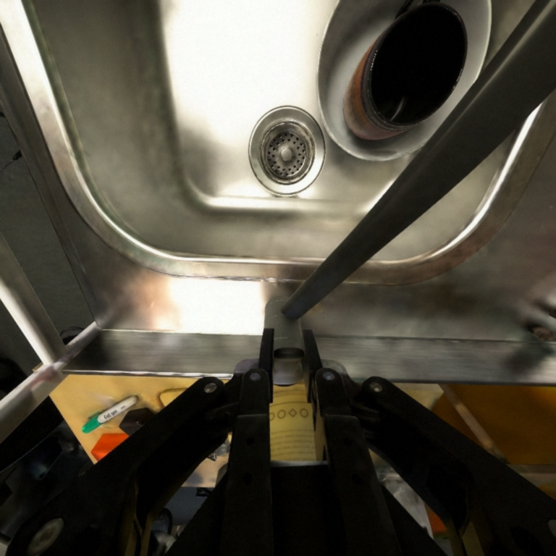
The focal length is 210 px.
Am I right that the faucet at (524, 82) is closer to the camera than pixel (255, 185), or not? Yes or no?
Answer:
Yes.
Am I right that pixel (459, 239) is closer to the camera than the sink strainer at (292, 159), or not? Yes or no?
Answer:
Yes.
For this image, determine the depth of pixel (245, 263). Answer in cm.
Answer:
24.4 centimeters.
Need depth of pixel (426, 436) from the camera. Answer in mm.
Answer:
67 millimeters.
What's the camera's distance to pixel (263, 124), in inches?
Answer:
12.1 inches.
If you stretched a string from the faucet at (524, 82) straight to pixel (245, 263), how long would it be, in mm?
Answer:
217 millimeters.
